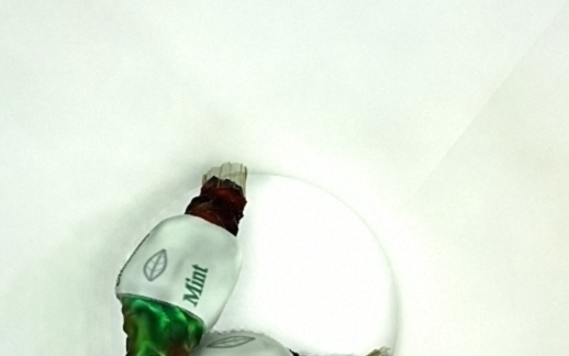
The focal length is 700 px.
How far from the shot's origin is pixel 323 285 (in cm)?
15.1

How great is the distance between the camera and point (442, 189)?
0.372ft

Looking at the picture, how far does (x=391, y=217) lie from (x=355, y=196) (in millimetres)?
12

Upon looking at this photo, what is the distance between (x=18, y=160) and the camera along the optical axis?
0.10m

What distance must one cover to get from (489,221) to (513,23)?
0.106 ft

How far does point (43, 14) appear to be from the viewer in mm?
91

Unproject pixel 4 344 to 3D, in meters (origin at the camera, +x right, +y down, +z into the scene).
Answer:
(-0.042, 0.025, 0.105)

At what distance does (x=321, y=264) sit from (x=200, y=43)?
6.2cm

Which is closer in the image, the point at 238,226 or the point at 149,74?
the point at 149,74

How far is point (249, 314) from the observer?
149 millimetres

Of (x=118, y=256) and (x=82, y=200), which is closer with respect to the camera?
(x=82, y=200)

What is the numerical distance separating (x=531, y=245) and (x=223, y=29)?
55 mm

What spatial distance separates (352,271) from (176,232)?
0.04 m

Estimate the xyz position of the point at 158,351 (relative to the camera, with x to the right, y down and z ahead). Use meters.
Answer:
(-0.023, 0.032, 0.129)

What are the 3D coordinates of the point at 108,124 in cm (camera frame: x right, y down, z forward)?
(-3.0, -0.9, 11.9)

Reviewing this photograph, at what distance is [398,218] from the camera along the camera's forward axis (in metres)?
0.14

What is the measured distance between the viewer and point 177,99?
0.405ft

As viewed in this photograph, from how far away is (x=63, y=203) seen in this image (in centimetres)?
12.1

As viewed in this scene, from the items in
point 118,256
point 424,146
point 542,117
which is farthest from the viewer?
point 118,256

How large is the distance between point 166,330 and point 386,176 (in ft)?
0.17

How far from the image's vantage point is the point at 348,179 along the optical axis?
145 millimetres

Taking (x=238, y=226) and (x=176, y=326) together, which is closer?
(x=176, y=326)

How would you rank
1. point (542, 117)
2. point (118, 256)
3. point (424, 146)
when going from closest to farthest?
point (542, 117) < point (424, 146) < point (118, 256)
